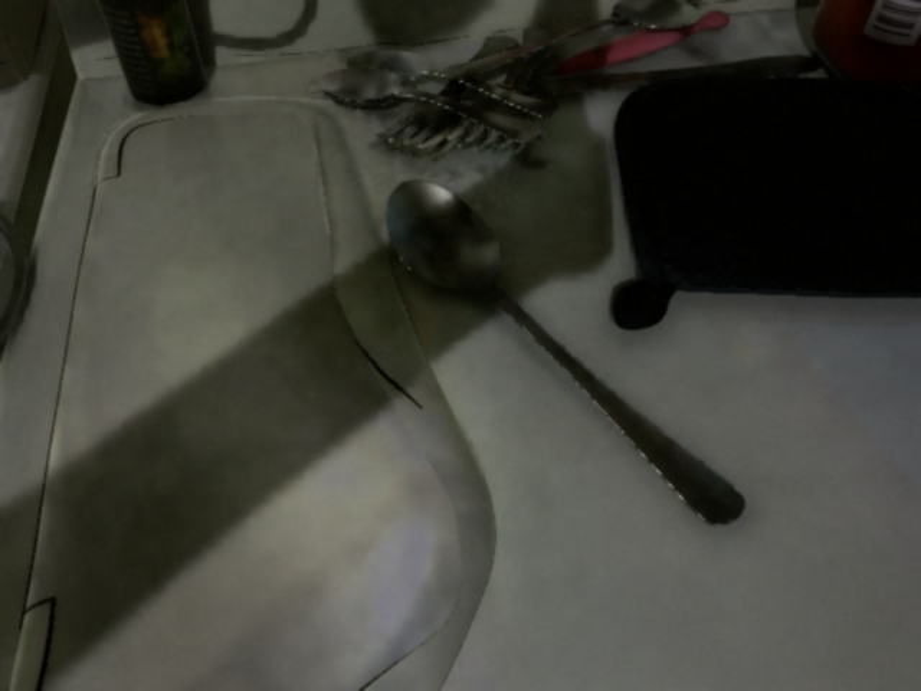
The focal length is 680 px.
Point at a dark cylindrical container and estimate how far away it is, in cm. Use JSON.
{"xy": [174, 69], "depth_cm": 35.5}
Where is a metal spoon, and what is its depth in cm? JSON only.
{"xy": [438, 238], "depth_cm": 28.8}
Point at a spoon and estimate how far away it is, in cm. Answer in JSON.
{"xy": [367, 88], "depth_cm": 37.3}
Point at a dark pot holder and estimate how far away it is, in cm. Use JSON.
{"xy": [812, 154], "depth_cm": 31.6}
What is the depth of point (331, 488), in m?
0.199
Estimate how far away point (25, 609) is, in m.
0.192
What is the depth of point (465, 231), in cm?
28.8
